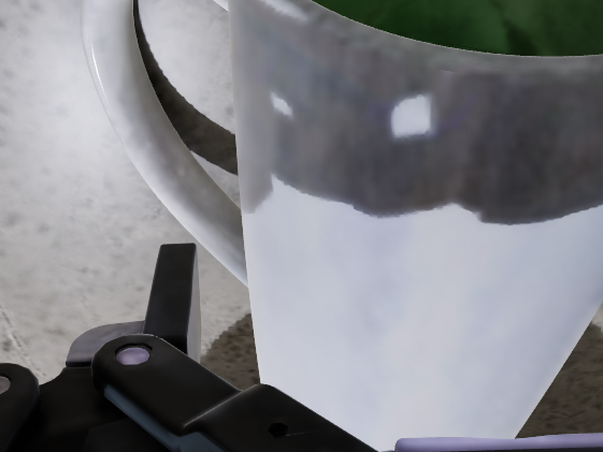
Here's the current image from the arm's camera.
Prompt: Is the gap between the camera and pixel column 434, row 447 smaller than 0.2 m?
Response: Yes

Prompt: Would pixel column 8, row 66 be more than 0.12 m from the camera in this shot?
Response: Yes

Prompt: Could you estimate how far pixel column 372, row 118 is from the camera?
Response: About 0.108 m

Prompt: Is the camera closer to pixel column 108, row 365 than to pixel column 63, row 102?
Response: Yes

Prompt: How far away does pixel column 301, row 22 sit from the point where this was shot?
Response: About 0.106 m

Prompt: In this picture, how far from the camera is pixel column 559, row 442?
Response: About 0.100 m

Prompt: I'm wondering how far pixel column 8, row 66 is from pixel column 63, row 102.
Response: About 0.017 m

